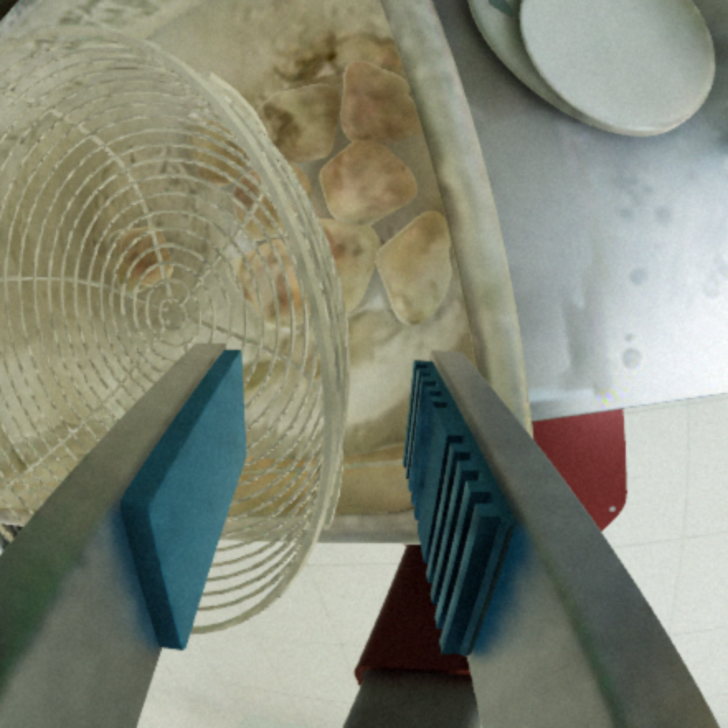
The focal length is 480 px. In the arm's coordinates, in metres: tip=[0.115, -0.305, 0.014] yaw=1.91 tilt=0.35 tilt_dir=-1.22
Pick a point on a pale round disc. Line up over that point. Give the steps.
Pale round disc: pixel (585, 52)
Spot straight below the gripper: (345, 388)
Offset right in the image: about 0.062 m
Offset up in the image: about 0.135 m
Image right, in the arm's axes = (cos(yaw), sin(yaw)) = (cos(1.91), sin(1.91)) = (-0.333, 0.943)
Image up, in the arm's axes = (-sin(yaw), cos(yaw)) = (-0.943, -0.333)
Move = offset right * image right + offset up * image up = 0.062 * (-0.333, 0.943) + 0.135 * (-0.943, -0.333) = (-0.148, 0.014) m
Goal = tip + move = (0.115, -0.305) + (-0.148, 0.014) = (-0.033, -0.291) m
Length of the move = sqrt((-0.148)^2 + 0.014^2) = 0.149 m
Lined up already (within 0.02 m)? 0.149 >= 0.02, so no
